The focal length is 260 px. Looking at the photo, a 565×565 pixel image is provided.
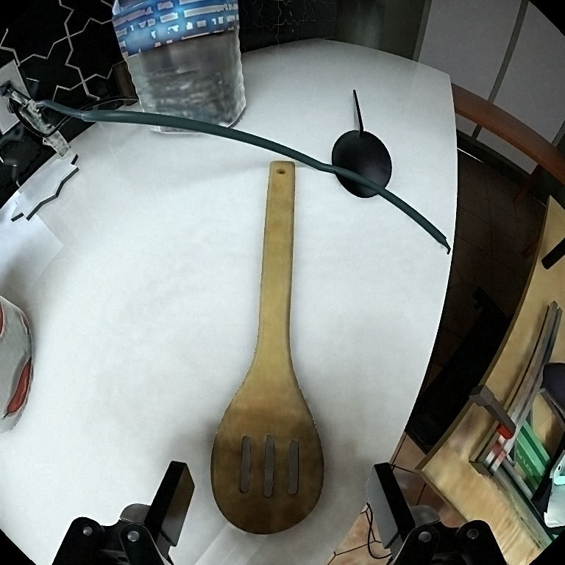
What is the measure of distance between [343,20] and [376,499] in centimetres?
189.3

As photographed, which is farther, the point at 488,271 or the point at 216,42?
the point at 488,271

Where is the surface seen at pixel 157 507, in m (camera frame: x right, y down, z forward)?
(-0.047, 0.085, 0.063)

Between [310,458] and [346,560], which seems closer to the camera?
[310,458]

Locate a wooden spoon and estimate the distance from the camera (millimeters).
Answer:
(266, 404), 132 millimeters

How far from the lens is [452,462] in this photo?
27.0 centimetres

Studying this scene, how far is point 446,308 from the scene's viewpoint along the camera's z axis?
48.40 inches

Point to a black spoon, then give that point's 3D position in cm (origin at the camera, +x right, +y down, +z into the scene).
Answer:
(353,155), at (7.8, -13.9, 25.3)

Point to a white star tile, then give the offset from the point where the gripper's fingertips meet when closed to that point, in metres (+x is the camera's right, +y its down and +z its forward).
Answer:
[57, 173], offset (-0.342, -0.254, 0.159)

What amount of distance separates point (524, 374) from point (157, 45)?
73.8cm

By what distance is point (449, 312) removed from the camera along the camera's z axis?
1218mm

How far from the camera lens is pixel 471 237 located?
1492mm

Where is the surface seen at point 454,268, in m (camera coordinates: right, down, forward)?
(1.069, -0.089, 1.361)

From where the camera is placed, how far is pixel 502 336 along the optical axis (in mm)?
965

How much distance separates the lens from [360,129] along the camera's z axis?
24.6 cm

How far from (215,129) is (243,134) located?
0.027m

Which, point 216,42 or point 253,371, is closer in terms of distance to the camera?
point 253,371

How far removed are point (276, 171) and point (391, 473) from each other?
24.4 centimetres

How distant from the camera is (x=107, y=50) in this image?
10.91 inches

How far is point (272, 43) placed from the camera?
660mm
